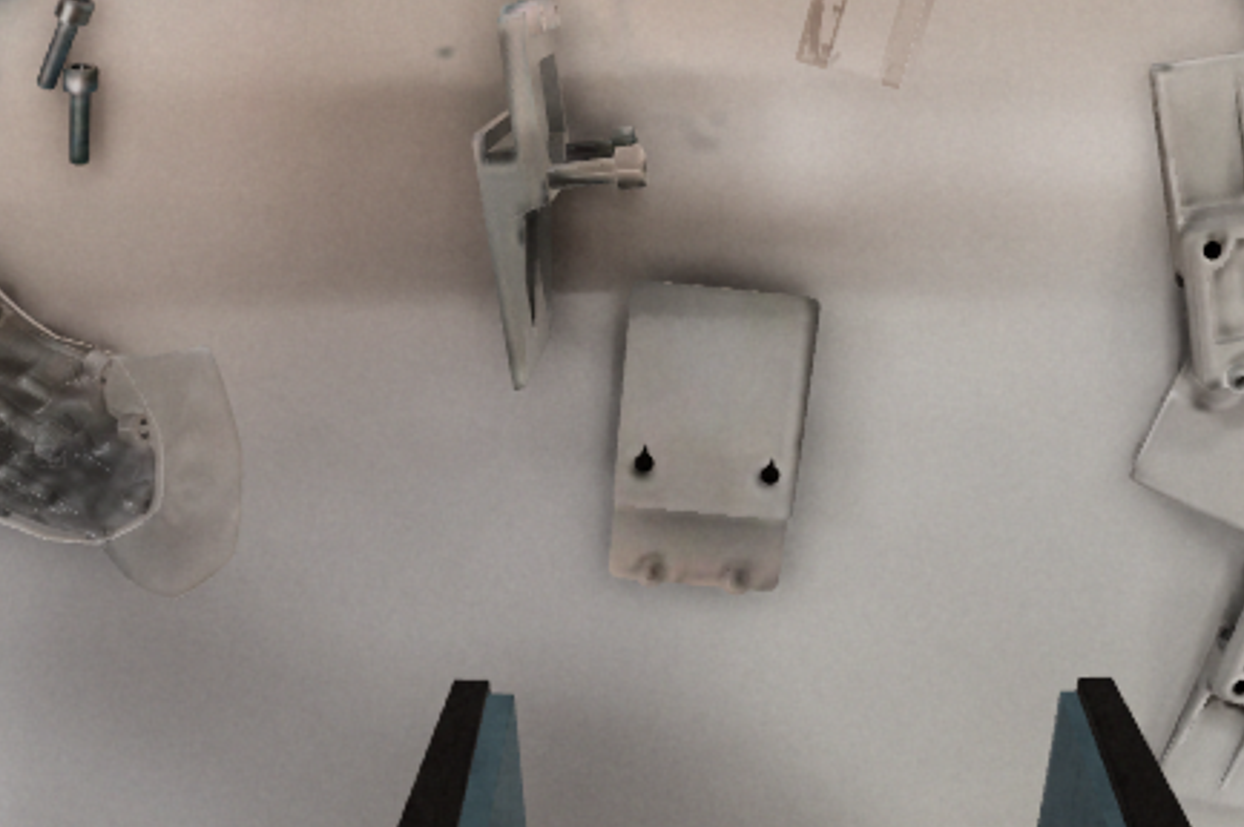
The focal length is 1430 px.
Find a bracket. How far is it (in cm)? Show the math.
Pixel: (711, 435)
Edge pixels: (618, 430), (801, 449)
Span in pixels = √((801 - 618)² + (449 - 430)²) = 184 px
Actual span ≈ 4.6 cm
Distance from the camera = focal length · actual span / span in pixels = 1430 · 4.6 / 184 = 35.7 cm
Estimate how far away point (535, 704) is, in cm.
40.8
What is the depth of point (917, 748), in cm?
41.4
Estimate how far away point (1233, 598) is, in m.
0.396
